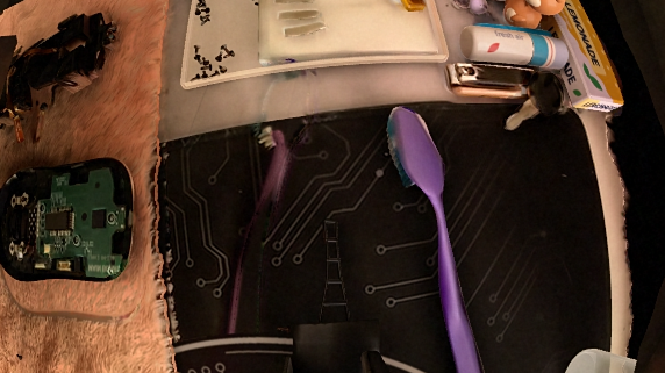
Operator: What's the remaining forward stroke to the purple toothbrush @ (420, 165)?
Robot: ~42 mm.
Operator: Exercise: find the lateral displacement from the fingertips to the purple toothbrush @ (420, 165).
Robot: 34 mm right.
